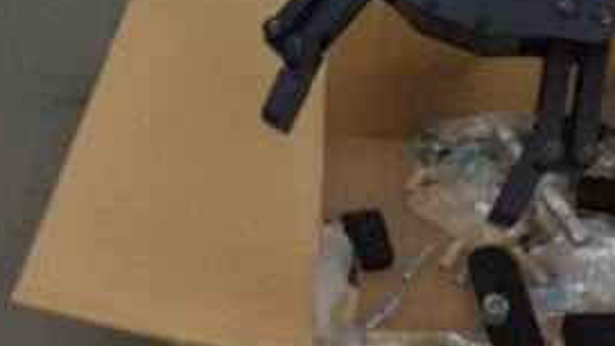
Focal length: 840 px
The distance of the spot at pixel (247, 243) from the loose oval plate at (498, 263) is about 22 centimeters.
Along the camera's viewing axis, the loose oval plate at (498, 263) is 56 centimeters out.
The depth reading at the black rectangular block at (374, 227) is 58 centimeters.
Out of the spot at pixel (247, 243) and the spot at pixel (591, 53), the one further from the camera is the spot at pixel (247, 243).
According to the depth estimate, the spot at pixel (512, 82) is 62 centimeters from the camera.
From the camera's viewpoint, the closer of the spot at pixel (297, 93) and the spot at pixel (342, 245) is the spot at pixel (297, 93).
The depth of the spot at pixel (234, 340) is 36 centimeters.
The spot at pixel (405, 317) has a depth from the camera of 54 centimeters.
